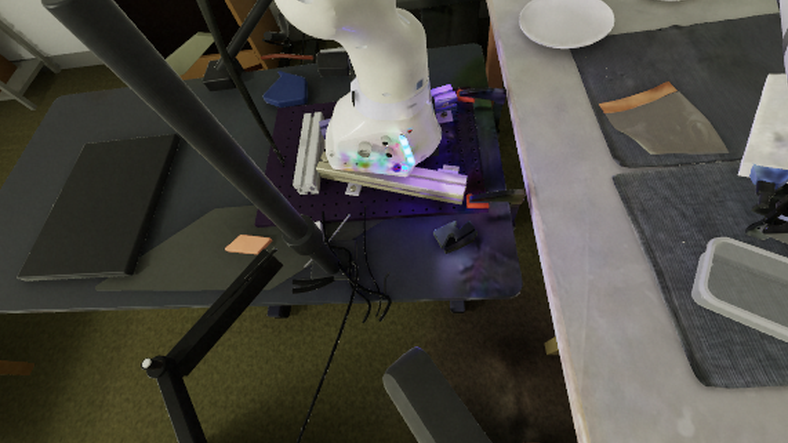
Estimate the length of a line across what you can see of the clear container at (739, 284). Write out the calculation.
Physical span ≈ 10.4 cm
Edge pixels: (757, 329), (782, 256)
Apparent span = √((782 - 757)² + (329 - 256)²) = 77 px
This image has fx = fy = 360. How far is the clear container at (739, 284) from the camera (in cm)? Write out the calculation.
Distance from the camera = focal length · physical span / apparent span = 360 · 10.4 / 77 = 48.6 cm
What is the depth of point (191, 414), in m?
0.396
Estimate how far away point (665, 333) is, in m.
0.505
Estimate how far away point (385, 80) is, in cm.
49.8
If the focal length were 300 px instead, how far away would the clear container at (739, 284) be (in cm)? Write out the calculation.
Distance from the camera = focal length · physical span / apparent span = 300 · 10.4 / 77 = 40.5 cm
